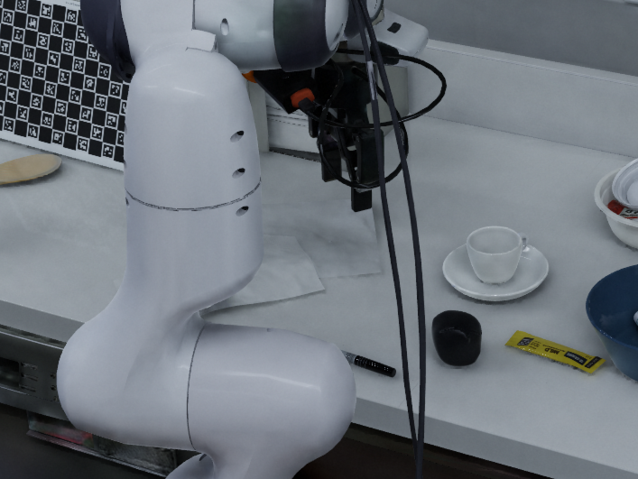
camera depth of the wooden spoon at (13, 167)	8.7 feet
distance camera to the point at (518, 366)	7.3 feet
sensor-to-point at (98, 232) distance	8.3 feet
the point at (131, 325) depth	5.5 feet
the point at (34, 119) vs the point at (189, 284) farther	the point at (34, 119)
